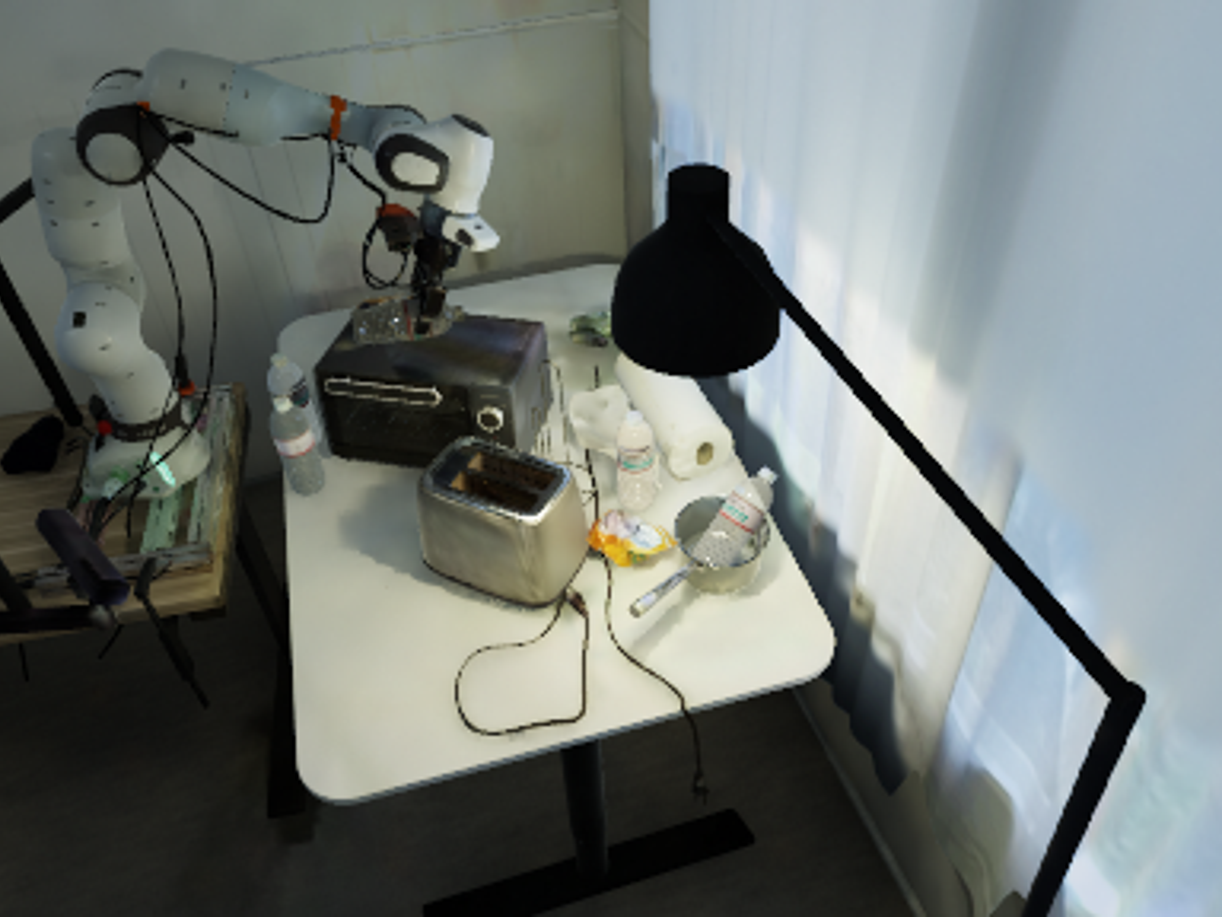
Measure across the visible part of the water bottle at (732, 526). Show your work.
Physical size ≈ 15.8 cm
Edges: (708, 563), (765, 478)
Size in pixels = √((765 − 708)² + (563 − 478)²) = 102 px
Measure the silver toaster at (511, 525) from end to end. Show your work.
Physical size ≈ 28.6 cm
Edges: (417, 494), (588, 551)
Size in pixels = √((588 − 417)² + (551 − 494)²) = 180 px
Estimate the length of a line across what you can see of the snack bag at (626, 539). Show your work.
Physical size ≈ 11.0 cm
Edges: (592, 525), (655, 552)
Size in pixels = √((655 − 592)² + (552 − 525)²) = 69 px
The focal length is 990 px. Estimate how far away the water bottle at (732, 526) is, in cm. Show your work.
Distance from the camera = focal length × physical size ÷ size in pixels = 990 × 15.8 ÷ 102 = 153.4 cm
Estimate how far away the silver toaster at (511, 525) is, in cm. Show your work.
Distance from the camera = focal length × physical size ÷ size in pixels = 990 × 28.6 ÷ 180 = 157.3 cm
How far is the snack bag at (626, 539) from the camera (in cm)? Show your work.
Distance from the camera = focal length × physical size ÷ size in pixels = 990 × 11.0 ÷ 69 = 157.8 cm
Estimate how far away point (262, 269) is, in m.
2.477
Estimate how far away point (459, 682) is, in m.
1.450
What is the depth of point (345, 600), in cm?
157.4
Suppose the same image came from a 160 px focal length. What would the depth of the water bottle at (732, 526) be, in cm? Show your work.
Distance from the camera = focal length × physical size ÷ size in pixels = 160 × 15.8 ÷ 102 = 24.8 cm
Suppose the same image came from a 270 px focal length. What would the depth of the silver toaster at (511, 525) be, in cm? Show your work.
Distance from the camera = focal length × physical size ÷ size in pixels = 270 × 28.6 ÷ 180 = 42.9 cm
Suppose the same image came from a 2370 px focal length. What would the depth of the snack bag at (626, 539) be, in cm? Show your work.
Distance from the camera = focal length × physical size ÷ size in pixels = 2370 × 11.0 ÷ 69 = 377.8 cm
